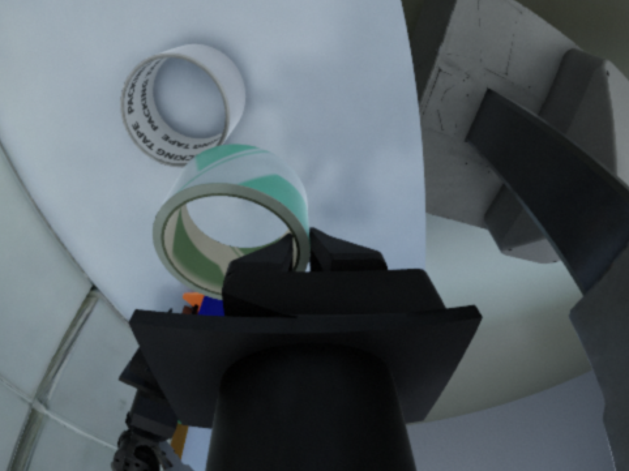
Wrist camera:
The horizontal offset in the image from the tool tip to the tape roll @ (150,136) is 11.5 centimeters left.
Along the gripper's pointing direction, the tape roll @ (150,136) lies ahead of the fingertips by 6.6 centimeters.
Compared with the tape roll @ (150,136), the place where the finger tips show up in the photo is lower.
